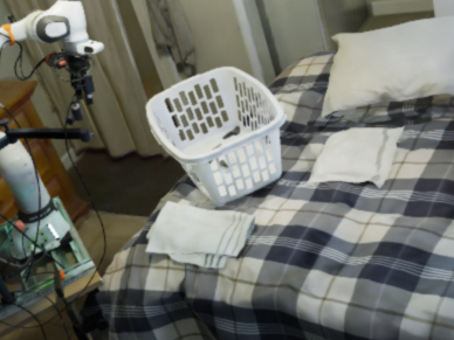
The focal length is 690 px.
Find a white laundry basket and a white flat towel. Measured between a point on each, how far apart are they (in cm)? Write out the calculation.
White laundry basket: pixel (236, 168), depth ≈ 255.7 cm
White flat towel: pixel (356, 162), depth ≈ 234.8 cm
Difference in the image plane ≈ 38.2 cm
Depth difference = 255.7 - 234.8 = 20.9 cm
Distance = √(difference in the image plane² + depth difference²) = √(38.2² + 20.9²) = 43.5 cm
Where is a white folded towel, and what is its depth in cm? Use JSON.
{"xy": [169, 235], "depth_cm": 230.3}
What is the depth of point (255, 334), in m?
2.084
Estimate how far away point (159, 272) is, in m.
2.284
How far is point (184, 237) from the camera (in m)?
2.268
